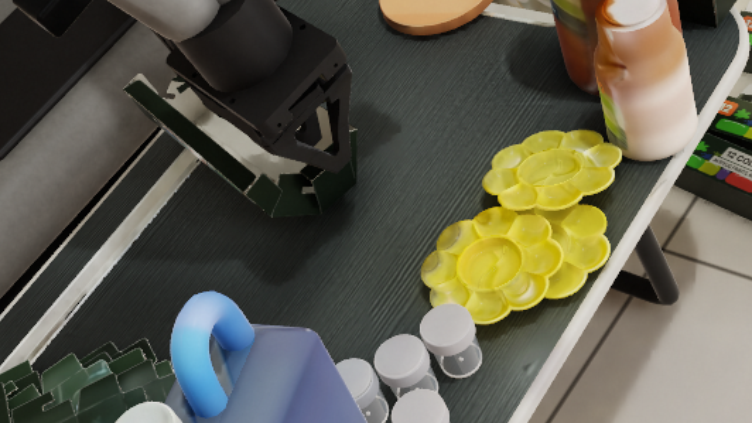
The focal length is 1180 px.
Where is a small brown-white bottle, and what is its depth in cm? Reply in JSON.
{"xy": [639, 118], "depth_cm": 68.7}
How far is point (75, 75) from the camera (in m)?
1.045
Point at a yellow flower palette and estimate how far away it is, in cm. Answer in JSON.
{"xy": [470, 272], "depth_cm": 69.5}
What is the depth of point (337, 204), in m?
0.779
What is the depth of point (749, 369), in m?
0.895
